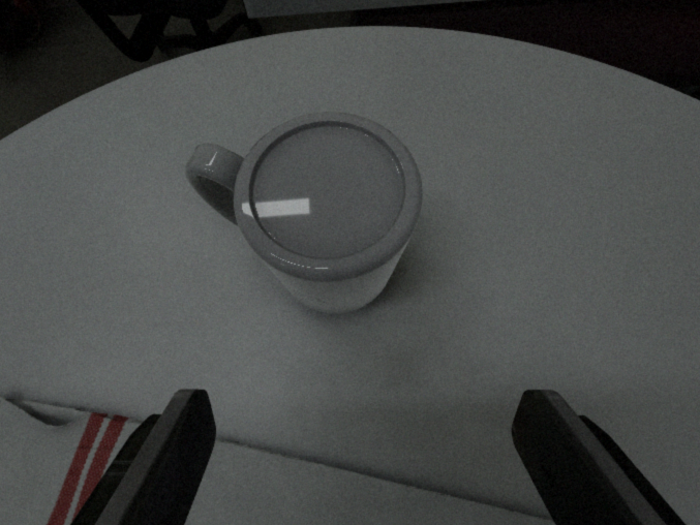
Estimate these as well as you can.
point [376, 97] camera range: 10.3 inches
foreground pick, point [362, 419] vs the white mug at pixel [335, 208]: the white mug at pixel [335, 208]
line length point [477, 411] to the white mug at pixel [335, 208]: 6.2 inches
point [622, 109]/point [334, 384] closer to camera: point [334, 384]
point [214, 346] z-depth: 7.8 inches
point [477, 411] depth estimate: 7.4 inches
